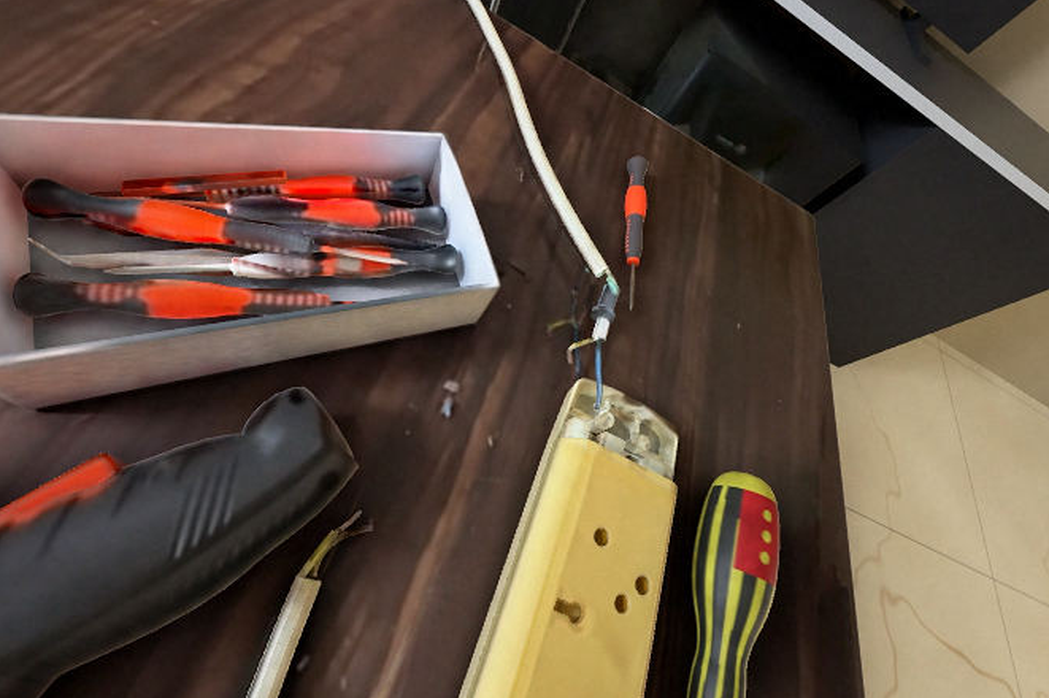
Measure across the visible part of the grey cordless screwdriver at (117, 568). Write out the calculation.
Actual size ≈ 4.8 cm
Edges: (52, 479), (160, 627)
Apparent size = √((160 − 52)² + (627 − 479)²) = 183 px
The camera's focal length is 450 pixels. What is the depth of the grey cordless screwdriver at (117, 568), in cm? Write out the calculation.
Distance from the camera = focal length × actual size ÷ apparent size = 450 × 4.8 ÷ 183 = 11.8 cm
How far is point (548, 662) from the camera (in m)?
0.149
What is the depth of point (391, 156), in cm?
21.4
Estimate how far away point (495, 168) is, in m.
0.274
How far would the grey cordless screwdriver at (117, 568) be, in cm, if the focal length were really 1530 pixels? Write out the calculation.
Distance from the camera = focal length × actual size ÷ apparent size = 1530 × 4.8 ÷ 183 = 40.1 cm
